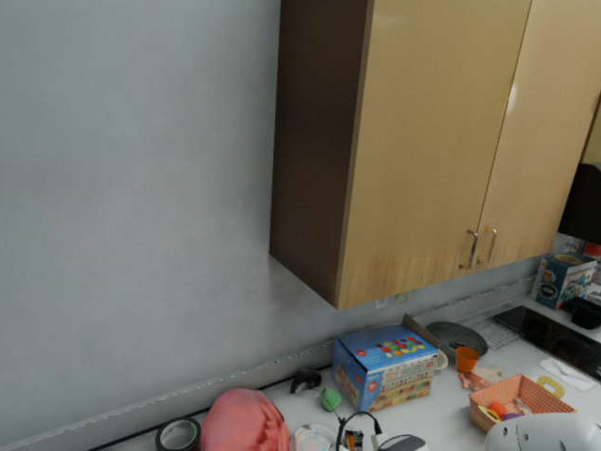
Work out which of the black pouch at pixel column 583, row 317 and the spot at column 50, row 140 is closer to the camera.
spot at column 50, row 140
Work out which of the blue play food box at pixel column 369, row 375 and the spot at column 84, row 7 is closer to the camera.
spot at column 84, row 7
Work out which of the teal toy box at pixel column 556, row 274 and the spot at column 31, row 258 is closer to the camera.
spot at column 31, row 258
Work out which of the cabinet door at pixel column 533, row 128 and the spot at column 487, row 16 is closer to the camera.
spot at column 487, row 16
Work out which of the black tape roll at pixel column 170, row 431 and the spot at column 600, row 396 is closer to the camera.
black tape roll at pixel column 170, row 431
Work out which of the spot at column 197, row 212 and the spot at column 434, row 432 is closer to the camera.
spot at column 197, row 212
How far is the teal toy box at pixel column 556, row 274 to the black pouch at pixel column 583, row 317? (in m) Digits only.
0.223
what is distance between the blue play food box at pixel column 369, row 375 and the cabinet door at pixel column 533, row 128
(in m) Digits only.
0.839
